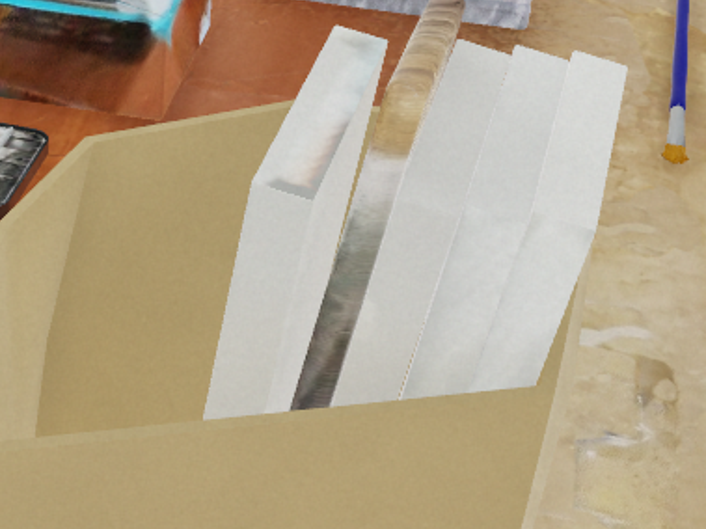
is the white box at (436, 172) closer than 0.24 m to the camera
no

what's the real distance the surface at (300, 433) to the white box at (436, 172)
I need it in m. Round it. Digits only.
0.07

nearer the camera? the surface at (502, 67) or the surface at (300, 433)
surface at (300, 433)

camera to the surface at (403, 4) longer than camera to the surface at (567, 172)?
yes

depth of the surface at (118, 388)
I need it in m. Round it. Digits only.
0.53

